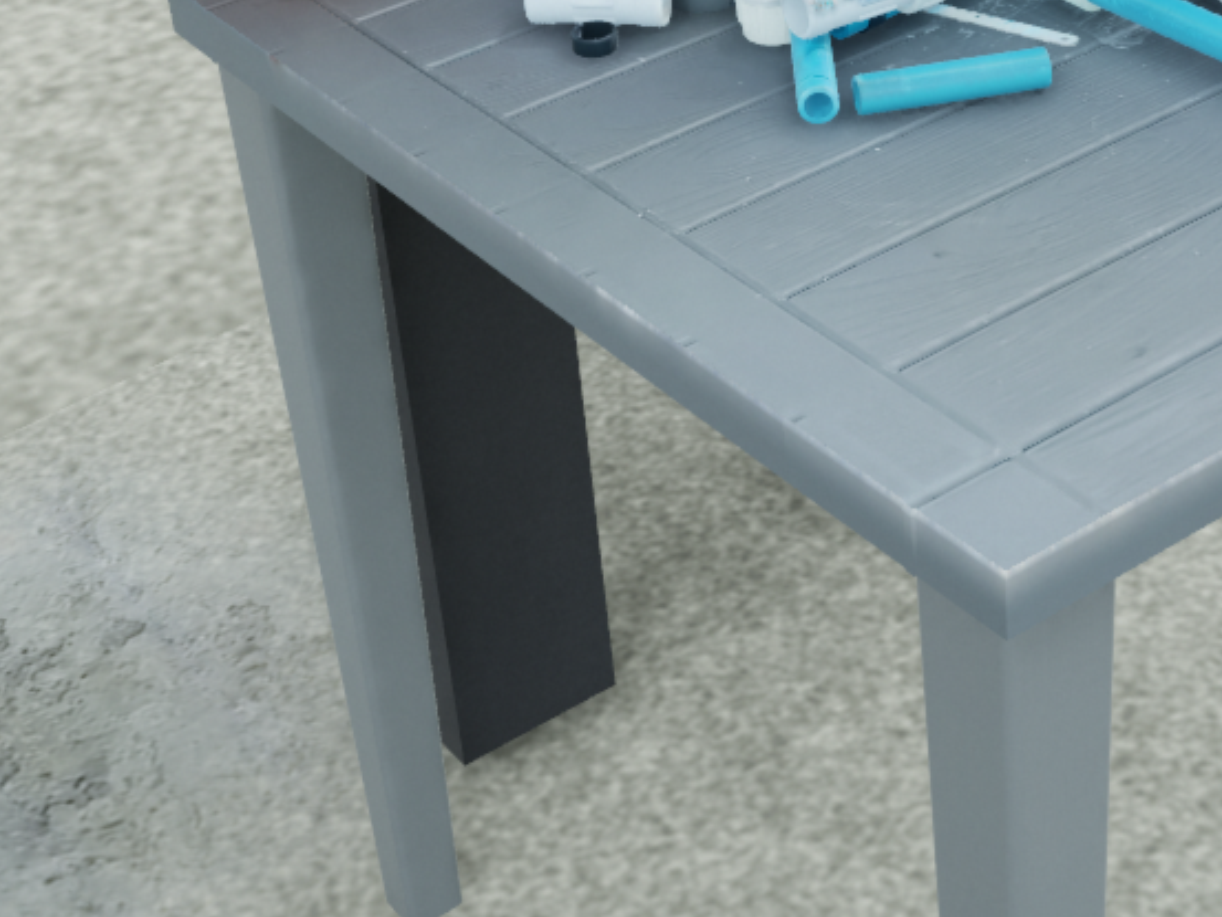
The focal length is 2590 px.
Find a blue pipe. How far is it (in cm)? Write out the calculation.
Pixel: (938, 78)
Opposite edges: (853, 96), (1051, 66)
Size in the image = √((1051 − 853)² + (96 − 66)²) = 200 px
True size ≈ 10.3 cm
Depth = focal length × true size / size in the image = 2590 × 10.3 / 200 = 133.4 cm
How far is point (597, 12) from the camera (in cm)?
143.0
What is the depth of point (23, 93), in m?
3.05
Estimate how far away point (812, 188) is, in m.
1.27
